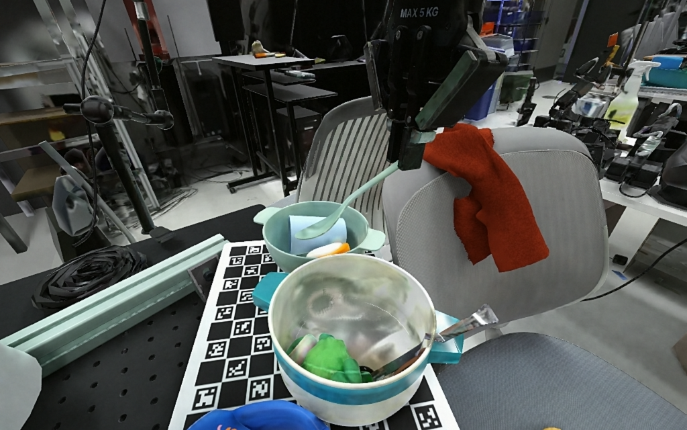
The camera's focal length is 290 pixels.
Query: Depth reading at the grey utensil seen at 471,323? No need to be exact. Reply in plain English.
Result: Estimated at 0.19 m.
Query: Find the depth of the red towel seen at 501,211. No need to be exact. Reply in plain English.
Result: Approximately 0.40 m.
Query: Along the viewing direction, how far away is the light green spoon seen at 332,219? No need to be exact. Reply in plain English.
Result: It's roughly 0.27 m from the lens.
Query: What is the distance between the grey utensil seen at 471,323 and the red towel seen at 501,211, measured point to point? No need to be exact. Reply in plain English.
Result: Around 0.26 m, point to point.
Query: If I'm looking through this camera, how far away is the spot at 32,405? No need to be exact. Reply in plain English.
Result: That's 0.22 m.
Query: What's the distance from my viewpoint to the spot at 608,76? No need to be exact. Reply in plain English.
Result: The camera is 0.94 m from the spot at 608,76.
Query: Which of the two, the spot at 229,371 or the spot at 563,191, is further from the camera? Reply in plain English.
Result: The spot at 563,191 is the more distant one.
